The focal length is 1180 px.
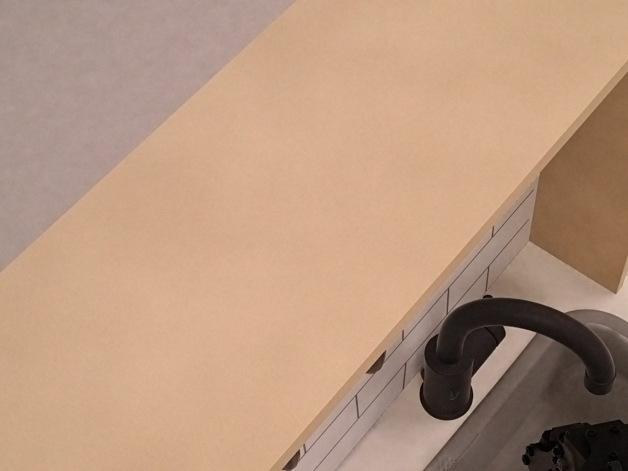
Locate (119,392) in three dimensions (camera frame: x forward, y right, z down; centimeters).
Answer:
(35.3, -5.8, 4.7)

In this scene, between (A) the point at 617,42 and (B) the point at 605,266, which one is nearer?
(A) the point at 617,42

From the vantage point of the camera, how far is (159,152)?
0.400m

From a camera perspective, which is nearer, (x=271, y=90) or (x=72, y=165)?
(x=271, y=90)

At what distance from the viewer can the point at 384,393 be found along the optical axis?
782mm

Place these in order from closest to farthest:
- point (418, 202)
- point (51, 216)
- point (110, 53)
point (418, 202) → point (51, 216) → point (110, 53)

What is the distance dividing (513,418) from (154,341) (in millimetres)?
517

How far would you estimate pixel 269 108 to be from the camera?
0.407 metres

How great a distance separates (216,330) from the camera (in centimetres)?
36.2

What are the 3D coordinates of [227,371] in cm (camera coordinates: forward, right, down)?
(35.4, -2.6, 4.1)

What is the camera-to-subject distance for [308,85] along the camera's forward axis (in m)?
0.412

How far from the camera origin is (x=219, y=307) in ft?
1.202

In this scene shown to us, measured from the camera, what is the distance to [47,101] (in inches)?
73.20

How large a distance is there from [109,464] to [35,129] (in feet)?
5.091

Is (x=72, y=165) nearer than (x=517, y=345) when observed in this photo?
No

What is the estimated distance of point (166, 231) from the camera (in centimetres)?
38.3

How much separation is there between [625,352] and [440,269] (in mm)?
502

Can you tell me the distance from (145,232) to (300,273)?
53 mm

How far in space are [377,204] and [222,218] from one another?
0.050 metres

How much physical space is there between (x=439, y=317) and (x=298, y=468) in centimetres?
14.5

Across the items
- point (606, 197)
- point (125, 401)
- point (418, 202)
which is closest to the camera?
point (125, 401)

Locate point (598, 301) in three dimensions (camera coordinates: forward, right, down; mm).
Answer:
(839, 202, 47)

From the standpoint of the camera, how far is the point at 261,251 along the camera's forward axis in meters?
0.376
